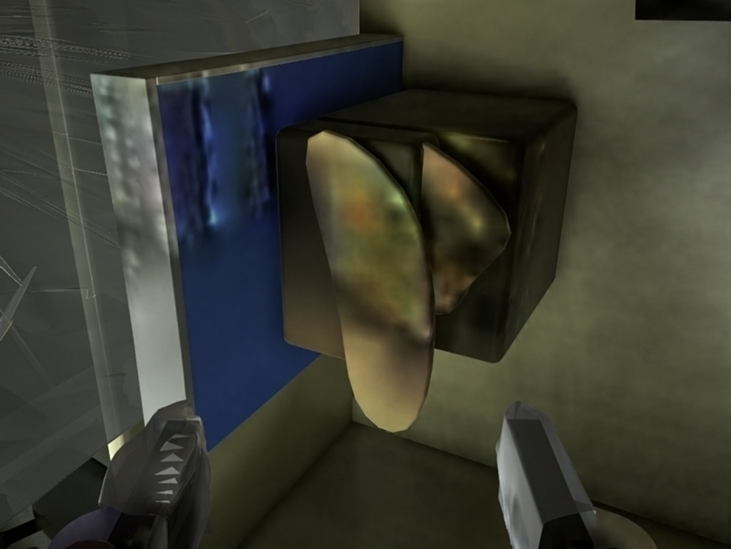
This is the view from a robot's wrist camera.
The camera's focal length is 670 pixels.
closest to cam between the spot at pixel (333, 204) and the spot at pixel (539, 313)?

the spot at pixel (333, 204)

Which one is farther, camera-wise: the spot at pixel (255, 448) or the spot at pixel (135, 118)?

the spot at pixel (255, 448)

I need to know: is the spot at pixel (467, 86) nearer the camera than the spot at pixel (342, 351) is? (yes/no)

no

